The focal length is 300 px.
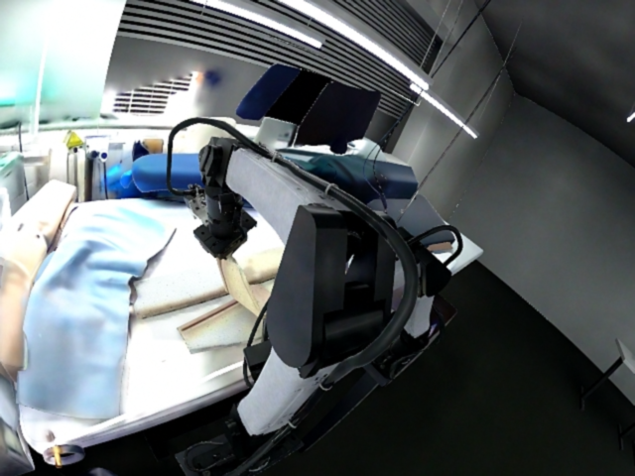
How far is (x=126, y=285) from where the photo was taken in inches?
23.85

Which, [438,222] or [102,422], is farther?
[438,222]

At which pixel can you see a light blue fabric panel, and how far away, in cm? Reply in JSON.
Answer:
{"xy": [62, 369], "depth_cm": 36.1}

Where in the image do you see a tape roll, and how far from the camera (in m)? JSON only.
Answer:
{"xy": [69, 447], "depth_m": 0.273}

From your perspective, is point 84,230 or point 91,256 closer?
point 91,256

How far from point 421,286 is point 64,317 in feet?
2.285

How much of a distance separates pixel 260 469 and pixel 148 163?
945 millimetres

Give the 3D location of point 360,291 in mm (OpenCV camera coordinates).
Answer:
(37, 45, 247)

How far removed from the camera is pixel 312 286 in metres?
0.194

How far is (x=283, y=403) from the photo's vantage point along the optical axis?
10.89 inches

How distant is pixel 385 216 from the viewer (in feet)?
0.813

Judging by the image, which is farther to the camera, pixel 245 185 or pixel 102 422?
pixel 102 422

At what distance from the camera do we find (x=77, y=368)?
390 mm

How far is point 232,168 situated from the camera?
33.3 centimetres

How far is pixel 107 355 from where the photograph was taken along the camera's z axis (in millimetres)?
454

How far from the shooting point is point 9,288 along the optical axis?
0.352 m

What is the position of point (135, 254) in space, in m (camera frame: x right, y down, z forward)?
(-0.491, 0.044, 0.692)

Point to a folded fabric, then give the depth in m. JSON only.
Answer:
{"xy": [197, 292], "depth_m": 0.687}

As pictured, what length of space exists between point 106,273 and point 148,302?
5.15 inches

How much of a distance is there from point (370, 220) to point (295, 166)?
0.385 ft
